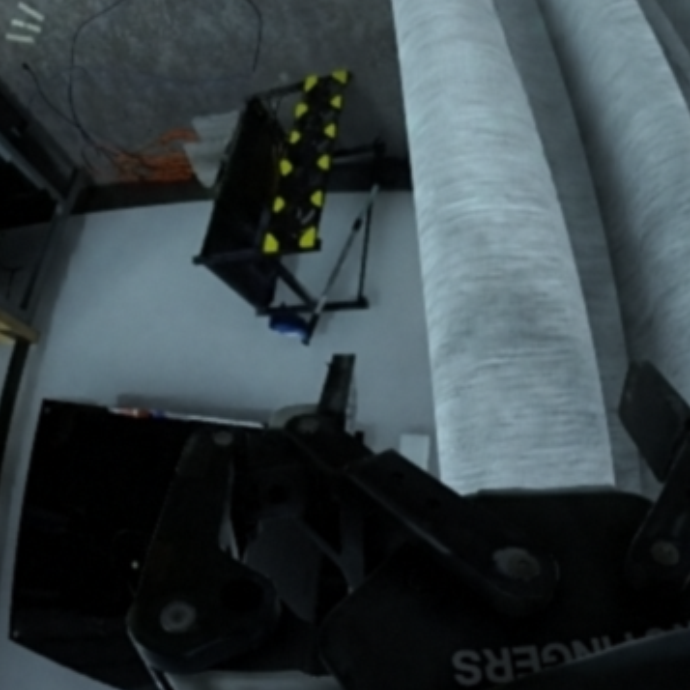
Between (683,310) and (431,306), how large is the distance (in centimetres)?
11.4

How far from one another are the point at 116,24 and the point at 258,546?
1587 millimetres

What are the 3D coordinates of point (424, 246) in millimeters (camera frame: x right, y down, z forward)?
(33, -41, 213)

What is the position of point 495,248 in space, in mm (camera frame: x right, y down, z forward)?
(57, -37, 190)

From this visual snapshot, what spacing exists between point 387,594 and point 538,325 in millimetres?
130

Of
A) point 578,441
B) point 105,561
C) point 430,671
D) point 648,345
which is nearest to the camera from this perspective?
point 430,671

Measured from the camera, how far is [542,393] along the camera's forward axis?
6.68 inches

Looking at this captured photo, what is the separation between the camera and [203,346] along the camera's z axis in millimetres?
1658

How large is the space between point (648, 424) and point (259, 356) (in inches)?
59.32

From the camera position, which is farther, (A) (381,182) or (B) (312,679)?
(A) (381,182)

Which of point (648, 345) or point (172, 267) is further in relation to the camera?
point (172, 267)

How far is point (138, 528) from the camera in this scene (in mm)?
1434

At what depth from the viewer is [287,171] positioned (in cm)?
133.4

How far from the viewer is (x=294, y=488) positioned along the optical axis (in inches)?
4.43

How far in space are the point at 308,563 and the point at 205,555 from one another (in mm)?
1324

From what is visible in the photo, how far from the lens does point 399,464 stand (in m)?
0.09

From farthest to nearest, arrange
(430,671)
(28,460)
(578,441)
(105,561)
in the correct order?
(28,460) → (105,561) → (578,441) → (430,671)

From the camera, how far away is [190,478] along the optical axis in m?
0.10

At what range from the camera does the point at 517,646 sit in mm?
63

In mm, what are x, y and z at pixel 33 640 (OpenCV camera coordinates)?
(-1072, 991, 1360)

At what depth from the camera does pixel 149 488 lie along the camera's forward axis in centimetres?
147.7

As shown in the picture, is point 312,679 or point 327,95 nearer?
point 312,679
